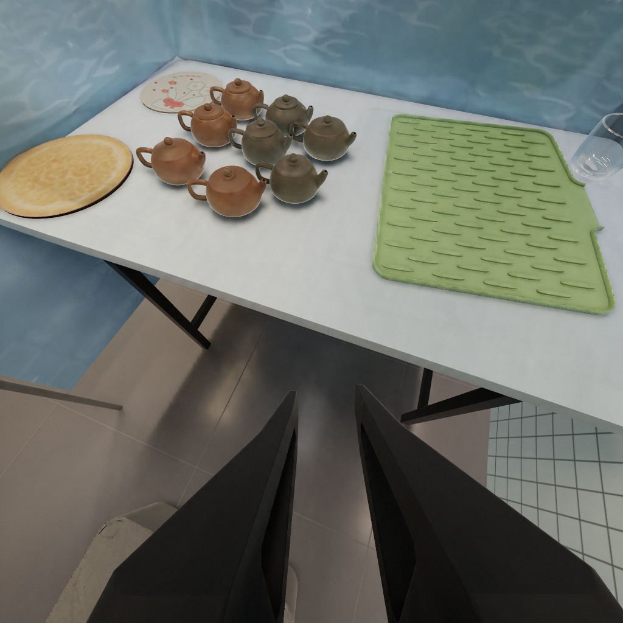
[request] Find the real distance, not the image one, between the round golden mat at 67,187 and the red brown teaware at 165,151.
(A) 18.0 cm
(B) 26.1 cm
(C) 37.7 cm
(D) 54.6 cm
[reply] A
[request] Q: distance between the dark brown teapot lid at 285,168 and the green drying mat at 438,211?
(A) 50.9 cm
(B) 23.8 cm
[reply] B
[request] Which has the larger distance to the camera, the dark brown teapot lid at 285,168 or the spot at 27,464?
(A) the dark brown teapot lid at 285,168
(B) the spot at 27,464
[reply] B
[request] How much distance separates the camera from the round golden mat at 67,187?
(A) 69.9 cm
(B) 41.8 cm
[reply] B
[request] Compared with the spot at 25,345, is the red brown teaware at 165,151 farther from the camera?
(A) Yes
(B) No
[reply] B
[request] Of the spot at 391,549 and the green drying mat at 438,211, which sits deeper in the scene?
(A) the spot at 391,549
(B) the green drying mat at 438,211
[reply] B
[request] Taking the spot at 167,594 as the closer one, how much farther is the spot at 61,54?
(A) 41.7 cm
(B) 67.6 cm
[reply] A
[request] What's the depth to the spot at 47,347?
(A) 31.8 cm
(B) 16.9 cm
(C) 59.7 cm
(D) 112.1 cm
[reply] C
